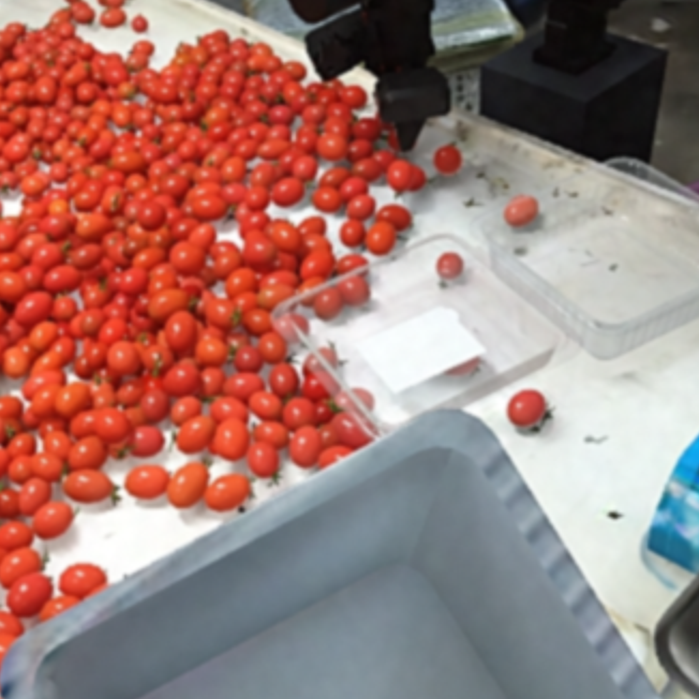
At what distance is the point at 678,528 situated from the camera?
56.1cm

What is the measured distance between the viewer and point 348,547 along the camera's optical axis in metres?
0.281

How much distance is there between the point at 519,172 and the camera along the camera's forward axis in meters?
0.910

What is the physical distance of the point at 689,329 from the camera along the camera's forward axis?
2.418 ft

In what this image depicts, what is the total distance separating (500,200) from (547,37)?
259mm

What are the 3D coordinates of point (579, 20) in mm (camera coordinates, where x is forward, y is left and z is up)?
(1013, -236, 340)

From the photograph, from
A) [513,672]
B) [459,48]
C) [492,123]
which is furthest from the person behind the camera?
[459,48]

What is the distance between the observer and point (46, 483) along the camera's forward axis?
64.1 cm

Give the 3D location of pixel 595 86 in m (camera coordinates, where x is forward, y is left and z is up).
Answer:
(1.020, -0.253, 0.273)

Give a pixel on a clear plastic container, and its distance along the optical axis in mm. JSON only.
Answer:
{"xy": [674, 256], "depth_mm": 800}

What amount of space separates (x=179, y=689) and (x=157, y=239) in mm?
592

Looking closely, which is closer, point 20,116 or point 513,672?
point 513,672

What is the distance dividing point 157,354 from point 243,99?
0.422 m

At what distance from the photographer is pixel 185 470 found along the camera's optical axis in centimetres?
62.9

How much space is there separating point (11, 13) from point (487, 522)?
1.285 m

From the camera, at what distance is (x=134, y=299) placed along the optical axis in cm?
78.5

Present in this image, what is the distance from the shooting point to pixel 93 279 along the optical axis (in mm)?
795

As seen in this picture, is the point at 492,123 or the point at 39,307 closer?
the point at 39,307
